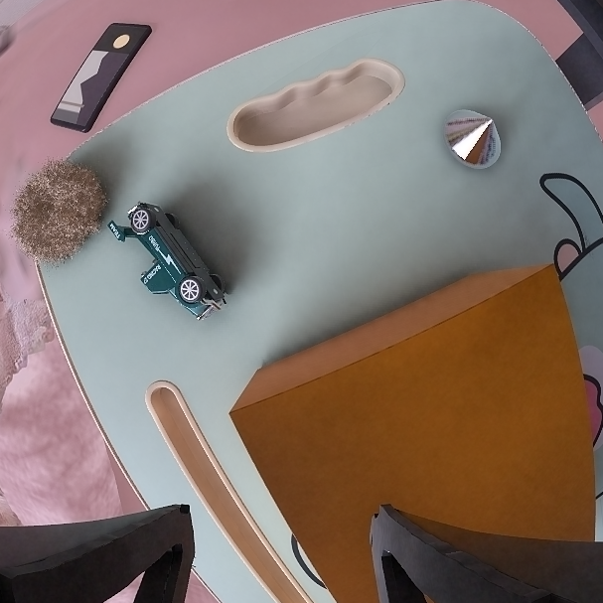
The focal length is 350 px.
To bring the jaws onto pixel (269, 265) vertically in the wrist view, the gripper should travel eight centimetres up.
Projected onto the approach axis, the distance from the fingertips to the fuzzy brown ball at (49, 205) comes to nine centimetres.
To center on the shiny striped cone, the arm must translate right.
